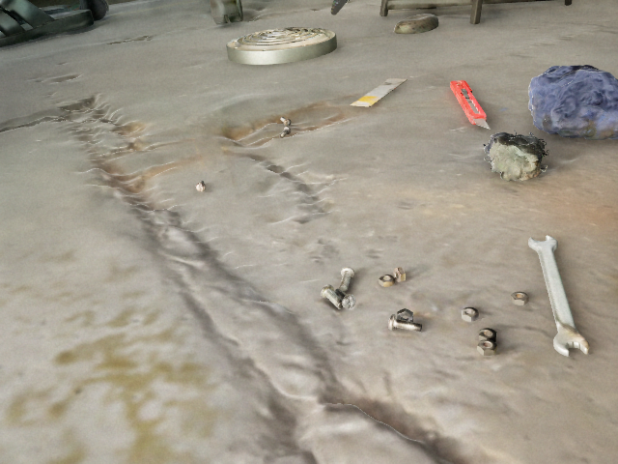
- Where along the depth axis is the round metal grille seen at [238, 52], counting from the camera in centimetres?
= 77
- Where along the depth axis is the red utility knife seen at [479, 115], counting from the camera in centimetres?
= 49
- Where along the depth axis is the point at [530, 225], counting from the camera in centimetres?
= 34
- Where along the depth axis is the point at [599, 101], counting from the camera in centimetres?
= 43
